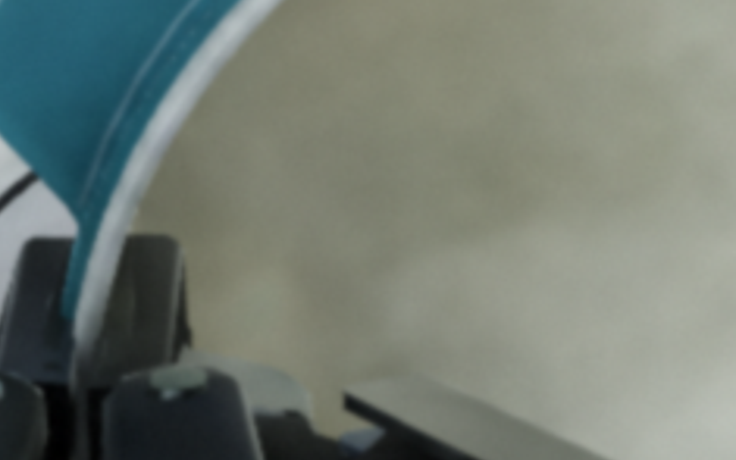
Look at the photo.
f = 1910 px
Where along the depth axis is point column 283, row 361, counting from the camera? (Unit: mm) Number only. 238
Depth of point column 233, row 398 from the viewer? (Unit: mm) Number only. 155
Say the depth of point column 389, row 23. (Unit: mm) Number only. 224
Could you check which is nearer to the camera, point column 624, row 111 or point column 54, row 120? point column 54, row 120
Estimate depth: point column 690, row 398. (Unit: mm) Number only. 246
depth of point column 436, row 183
(Unit: mm) Number only. 232
Distance, point column 690, row 398 to point column 233, row 398? (Unit: mm) Number only. 105
